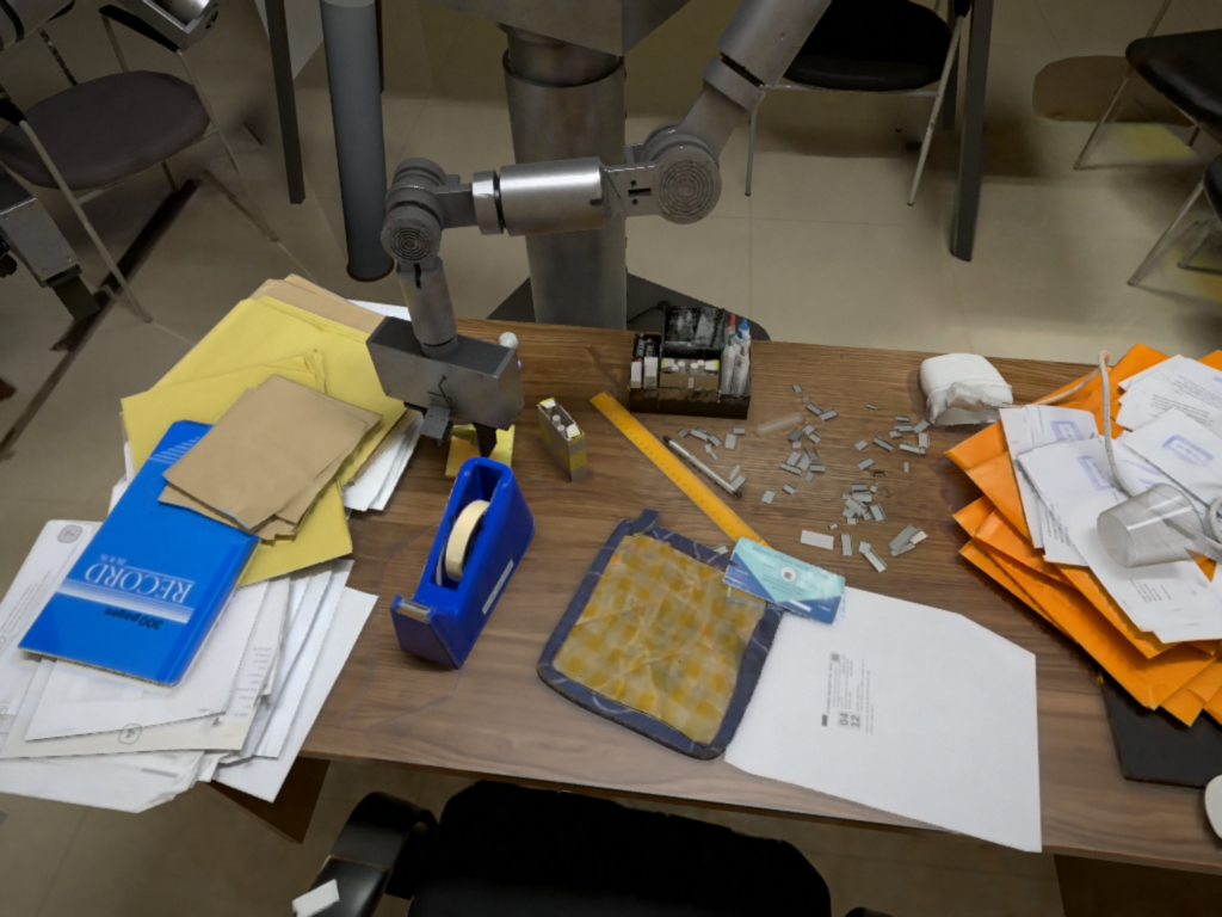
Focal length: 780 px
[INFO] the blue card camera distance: 82.6 cm
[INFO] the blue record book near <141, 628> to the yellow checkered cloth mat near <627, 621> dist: 48.5 cm
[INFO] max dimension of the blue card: 12.2 cm
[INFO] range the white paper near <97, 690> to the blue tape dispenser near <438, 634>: 33.7 cm
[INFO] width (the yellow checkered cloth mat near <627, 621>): 20.7 cm
